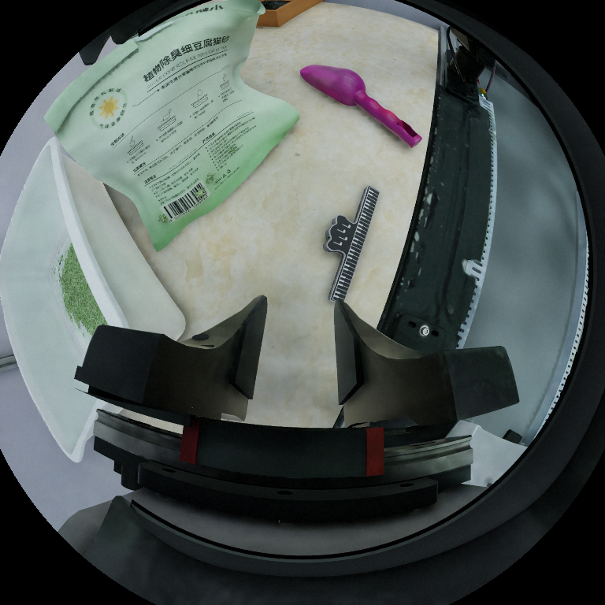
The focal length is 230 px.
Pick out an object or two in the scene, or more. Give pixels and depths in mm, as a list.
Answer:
- purple scoop (353, 87): 217 mm
- black bag clip (352, 235): 252 mm

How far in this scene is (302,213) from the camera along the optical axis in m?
0.266

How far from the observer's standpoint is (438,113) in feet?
0.791

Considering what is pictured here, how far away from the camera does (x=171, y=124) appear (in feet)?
0.520

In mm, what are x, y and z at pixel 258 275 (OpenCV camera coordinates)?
(-53, -33, 274)

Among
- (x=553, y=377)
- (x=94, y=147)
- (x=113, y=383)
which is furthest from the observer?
(x=553, y=377)

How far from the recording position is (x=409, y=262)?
262 millimetres

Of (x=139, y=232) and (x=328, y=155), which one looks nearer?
(x=328, y=155)

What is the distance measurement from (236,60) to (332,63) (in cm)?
20.1

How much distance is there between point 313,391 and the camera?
10.96 inches

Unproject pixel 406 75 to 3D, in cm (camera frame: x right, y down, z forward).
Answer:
(18.3, -40.3, 23.7)

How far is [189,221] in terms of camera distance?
27.2cm

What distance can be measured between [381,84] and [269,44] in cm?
24.7

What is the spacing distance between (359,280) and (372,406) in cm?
20.7

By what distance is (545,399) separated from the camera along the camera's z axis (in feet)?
0.917

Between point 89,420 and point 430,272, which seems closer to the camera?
point 89,420

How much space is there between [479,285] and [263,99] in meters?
0.381

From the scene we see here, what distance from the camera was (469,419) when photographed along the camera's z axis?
134 millimetres
